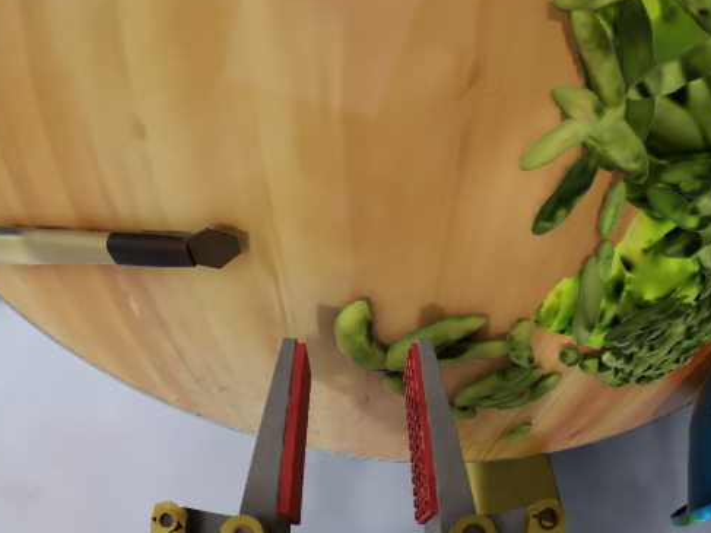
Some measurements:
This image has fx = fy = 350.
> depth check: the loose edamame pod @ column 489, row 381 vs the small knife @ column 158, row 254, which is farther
loose edamame pod
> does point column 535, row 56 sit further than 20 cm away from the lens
nope
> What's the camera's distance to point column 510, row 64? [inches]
3.2
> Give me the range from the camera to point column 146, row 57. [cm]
7.9
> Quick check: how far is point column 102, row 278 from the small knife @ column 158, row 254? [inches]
2.0
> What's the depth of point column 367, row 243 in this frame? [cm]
12.3
